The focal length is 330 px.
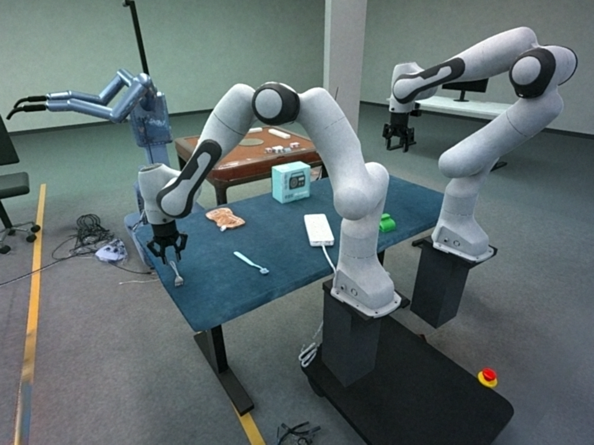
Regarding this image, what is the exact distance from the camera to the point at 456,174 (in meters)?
1.09

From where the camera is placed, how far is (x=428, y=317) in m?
1.42

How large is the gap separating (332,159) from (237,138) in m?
0.27

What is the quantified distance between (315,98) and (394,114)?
2.004ft

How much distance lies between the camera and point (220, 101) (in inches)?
35.19

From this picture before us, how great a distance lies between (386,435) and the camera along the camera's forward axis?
1212 mm

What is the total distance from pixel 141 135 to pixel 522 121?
6.860 feet

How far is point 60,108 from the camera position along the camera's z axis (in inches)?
69.16

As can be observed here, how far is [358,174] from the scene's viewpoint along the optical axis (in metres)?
0.83

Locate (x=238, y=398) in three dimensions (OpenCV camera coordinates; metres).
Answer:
(-0.259, 0.781, 1.464)

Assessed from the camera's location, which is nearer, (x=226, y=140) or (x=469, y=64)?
(x=226, y=140)

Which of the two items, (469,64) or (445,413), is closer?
(469,64)

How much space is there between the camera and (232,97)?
0.87 m

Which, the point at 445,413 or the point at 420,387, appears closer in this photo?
the point at 445,413

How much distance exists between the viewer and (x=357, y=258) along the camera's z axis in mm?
962

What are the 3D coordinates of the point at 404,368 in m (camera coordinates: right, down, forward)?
(0.477, 0.647, 1.464)

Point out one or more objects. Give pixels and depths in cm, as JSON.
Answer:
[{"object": "turquoise product box", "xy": [290, 175], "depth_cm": 163.7}, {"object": "white power strip", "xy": [318, 232], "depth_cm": 136.6}, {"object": "orange-brown package", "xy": [228, 219], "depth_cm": 149.9}]

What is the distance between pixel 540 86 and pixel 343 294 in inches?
30.44
